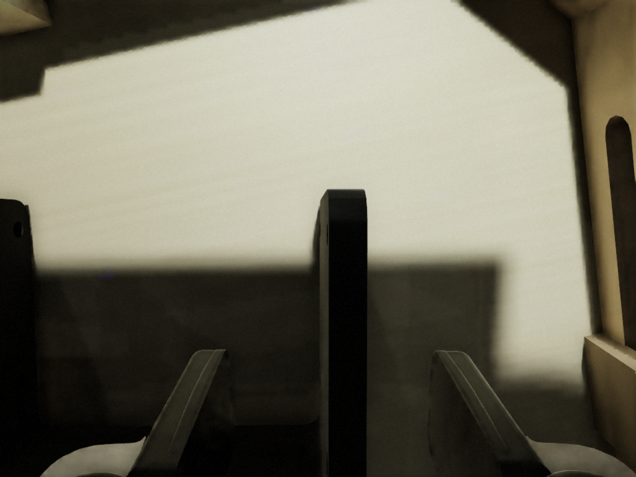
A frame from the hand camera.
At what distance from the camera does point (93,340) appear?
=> 133 mm
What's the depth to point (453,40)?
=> 121 mm
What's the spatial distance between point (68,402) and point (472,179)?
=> 130 mm
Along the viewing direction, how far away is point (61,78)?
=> 121 mm
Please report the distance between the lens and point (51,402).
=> 136 mm
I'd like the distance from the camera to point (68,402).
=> 137 mm
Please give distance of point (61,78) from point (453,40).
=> 100 mm
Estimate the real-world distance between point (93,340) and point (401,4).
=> 122 mm
